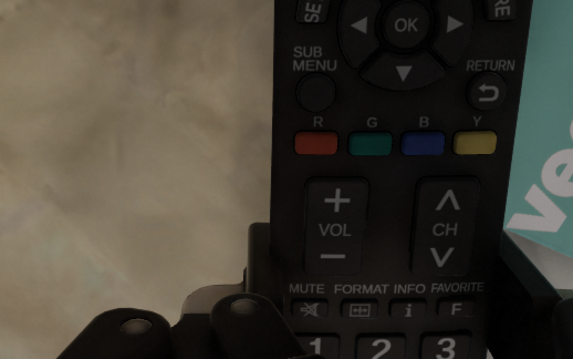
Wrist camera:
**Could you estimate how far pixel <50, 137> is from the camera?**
24.2 cm

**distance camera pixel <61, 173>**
24.2 cm

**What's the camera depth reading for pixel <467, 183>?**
14.1 cm

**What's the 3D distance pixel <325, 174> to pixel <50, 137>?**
13.8 cm

